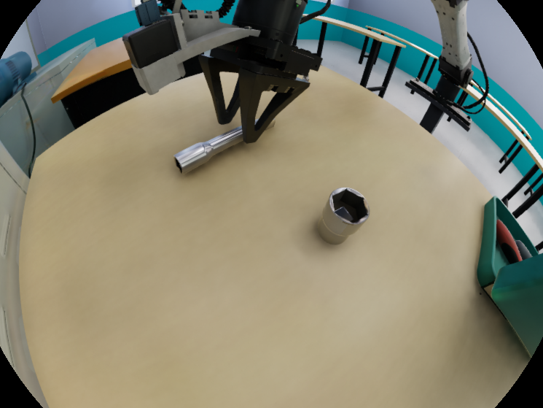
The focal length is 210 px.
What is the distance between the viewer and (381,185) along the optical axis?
20.4cm

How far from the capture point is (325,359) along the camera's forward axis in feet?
0.366

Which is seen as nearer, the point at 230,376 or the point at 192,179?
the point at 230,376

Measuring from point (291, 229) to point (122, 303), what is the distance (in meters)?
0.147

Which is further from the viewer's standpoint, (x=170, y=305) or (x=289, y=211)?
(x=289, y=211)

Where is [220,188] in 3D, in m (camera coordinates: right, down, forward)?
(-0.046, -0.014, 0.185)

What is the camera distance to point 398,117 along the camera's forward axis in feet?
1.002

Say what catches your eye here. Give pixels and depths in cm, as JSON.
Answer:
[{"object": "large silver socket", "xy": [345, 220], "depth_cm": 13.0}]

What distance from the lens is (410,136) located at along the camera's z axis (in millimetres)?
272

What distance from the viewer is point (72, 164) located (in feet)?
0.631

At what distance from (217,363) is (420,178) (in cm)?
28.5

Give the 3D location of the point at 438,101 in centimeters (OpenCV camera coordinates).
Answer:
(42.6, -26.0, 37.1)

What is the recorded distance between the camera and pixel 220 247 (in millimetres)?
154

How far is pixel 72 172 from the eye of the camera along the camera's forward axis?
185mm

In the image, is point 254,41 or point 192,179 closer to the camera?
point 254,41

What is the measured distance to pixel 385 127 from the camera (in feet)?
0.904

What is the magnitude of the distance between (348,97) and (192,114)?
0.260 meters

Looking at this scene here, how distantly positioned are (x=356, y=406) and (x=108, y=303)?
197 millimetres
